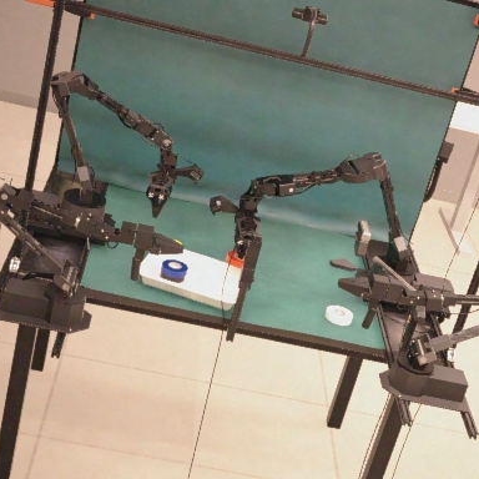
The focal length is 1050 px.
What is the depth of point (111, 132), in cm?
334.8
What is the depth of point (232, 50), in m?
3.252
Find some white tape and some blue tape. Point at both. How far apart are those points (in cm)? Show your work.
White tape: pixel (341, 318), depth ≈ 293.0 cm
Blue tape: pixel (176, 271), depth ≈ 288.8 cm
Offset in the image plane ≈ 47.5 cm
Depth offset = 293.0 - 288.8 = 4.2 cm
Distance = √(offset in the image plane² + depth offset²) = √(47.5² + 4.2²) = 47.7 cm
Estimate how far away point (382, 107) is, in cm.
335.1
